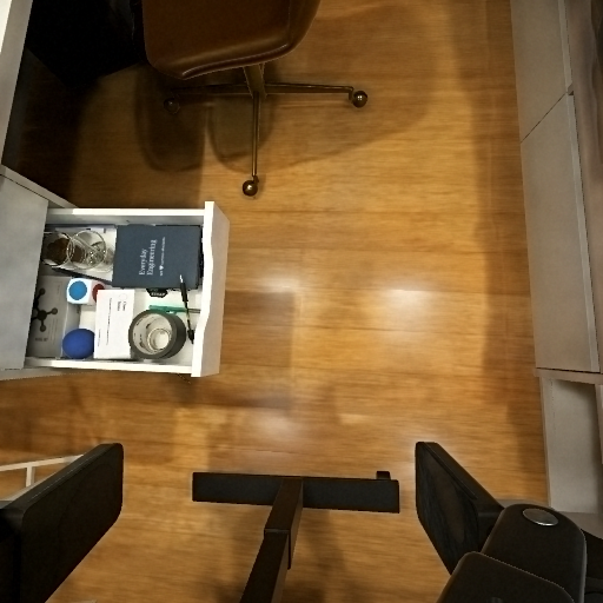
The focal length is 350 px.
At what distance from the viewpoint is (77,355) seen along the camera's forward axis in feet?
2.23

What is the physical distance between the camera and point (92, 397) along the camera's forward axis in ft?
4.05

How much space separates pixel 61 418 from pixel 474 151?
1743 millimetres

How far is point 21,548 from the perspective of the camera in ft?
0.21

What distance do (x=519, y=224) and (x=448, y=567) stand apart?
1.35m

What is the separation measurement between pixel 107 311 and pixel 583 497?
1.37m

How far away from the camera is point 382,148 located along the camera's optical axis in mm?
1264

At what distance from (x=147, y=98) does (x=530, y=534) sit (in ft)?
5.59

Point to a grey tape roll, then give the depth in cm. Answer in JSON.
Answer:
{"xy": [178, 338], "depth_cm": 68.0}

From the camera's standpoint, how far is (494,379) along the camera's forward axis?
1119 mm

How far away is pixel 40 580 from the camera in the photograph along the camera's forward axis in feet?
0.23

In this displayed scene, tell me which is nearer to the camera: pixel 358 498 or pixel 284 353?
pixel 358 498

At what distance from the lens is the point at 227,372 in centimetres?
120.1

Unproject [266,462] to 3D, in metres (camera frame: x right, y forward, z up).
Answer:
(-0.115, 1.148, -0.531)

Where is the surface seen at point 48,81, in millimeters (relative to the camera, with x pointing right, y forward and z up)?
(-1047, 1438, 910)

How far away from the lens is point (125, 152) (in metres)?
1.36

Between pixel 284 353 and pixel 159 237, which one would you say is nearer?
pixel 159 237

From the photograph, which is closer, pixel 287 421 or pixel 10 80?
pixel 10 80

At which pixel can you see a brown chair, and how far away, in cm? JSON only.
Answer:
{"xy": [183, 39], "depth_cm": 85.3}
